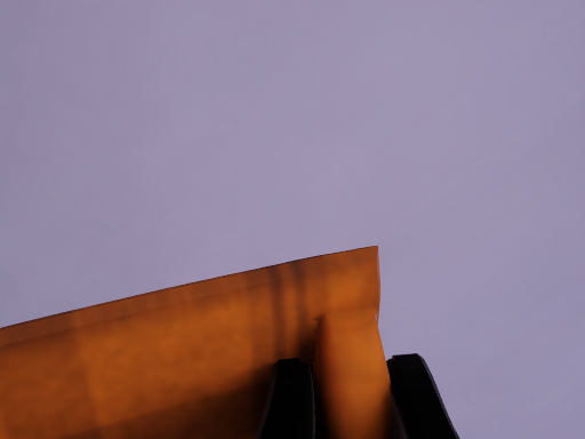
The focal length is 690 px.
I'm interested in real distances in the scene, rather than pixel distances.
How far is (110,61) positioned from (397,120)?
0.287m

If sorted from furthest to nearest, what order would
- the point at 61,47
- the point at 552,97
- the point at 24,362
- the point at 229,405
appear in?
the point at 552,97 > the point at 61,47 > the point at 229,405 > the point at 24,362

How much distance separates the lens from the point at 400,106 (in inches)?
27.39

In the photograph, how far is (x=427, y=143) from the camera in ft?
2.400

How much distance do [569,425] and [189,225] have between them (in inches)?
31.19

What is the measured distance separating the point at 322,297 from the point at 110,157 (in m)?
0.565

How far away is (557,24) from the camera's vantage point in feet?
2.239

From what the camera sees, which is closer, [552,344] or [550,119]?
[550,119]

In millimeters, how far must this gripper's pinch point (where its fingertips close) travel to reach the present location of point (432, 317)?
795

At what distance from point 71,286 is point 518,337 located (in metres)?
0.610

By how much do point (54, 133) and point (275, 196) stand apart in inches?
8.97

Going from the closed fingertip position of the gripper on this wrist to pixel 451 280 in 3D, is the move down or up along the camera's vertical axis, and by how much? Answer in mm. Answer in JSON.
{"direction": "down", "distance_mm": 43}

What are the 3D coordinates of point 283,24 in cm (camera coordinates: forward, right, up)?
(61.4, -0.8, 17.3)

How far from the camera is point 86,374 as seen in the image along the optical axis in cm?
10.9

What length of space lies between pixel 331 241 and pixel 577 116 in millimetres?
302

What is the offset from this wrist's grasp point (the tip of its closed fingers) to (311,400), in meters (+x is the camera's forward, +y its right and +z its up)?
(-0.019, -0.007, 0.004)

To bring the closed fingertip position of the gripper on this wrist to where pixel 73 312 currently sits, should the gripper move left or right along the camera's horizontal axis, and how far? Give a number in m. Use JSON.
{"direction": "left", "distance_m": 0.043}

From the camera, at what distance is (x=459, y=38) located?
2.182ft

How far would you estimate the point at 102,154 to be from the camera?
647 millimetres

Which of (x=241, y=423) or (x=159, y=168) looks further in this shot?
(x=159, y=168)

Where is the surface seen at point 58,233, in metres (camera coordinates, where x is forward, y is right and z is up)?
(0.688, -0.232, -0.014)

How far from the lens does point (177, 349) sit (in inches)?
4.47

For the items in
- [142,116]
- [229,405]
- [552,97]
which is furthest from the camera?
[552,97]

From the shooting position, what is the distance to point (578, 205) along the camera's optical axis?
84.3 cm

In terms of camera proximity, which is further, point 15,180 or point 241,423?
point 15,180

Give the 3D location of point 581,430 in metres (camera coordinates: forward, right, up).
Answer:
(1.174, 0.489, -0.357)

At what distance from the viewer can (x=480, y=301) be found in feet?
2.976
